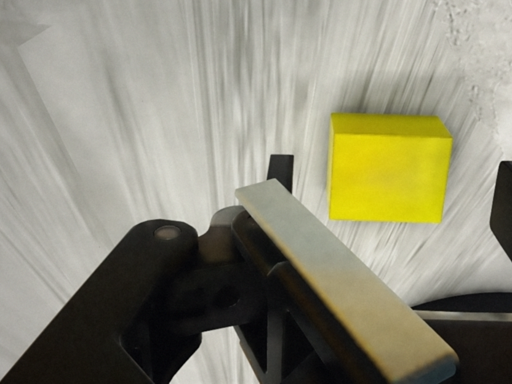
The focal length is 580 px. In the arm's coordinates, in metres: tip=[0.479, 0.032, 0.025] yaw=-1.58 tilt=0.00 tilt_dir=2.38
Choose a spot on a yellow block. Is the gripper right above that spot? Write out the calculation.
Yellow block: at (384, 162)
Going straight down, the gripper lands at: (389, 172)
Gap right in the image ≈ -0.002 m
Gap up in the image ≈ 0.003 m
Image right, in the arm's axes = (cos(yaw), sin(yaw)) = (cos(-1.58), sin(-1.58)) = (-0.009, -1.000)
Image up, in the arm's axes = (-sin(yaw), cos(yaw)) = (1.000, -0.009)
Move = gap right × image right + gap up × image up = -0.002 × (-0.009, -1.000) + 0.003 × (1.000, -0.009) = (0.003, 0.002) m
New position = tip + move = (0.479, 0.032) + (0.003, 0.002) = (0.482, 0.034) m
Length of the move = √(0.003² + 0.002²) = 0.004 m
Lined up (within 0.02 m)? 0.004 < 0.02, so yes
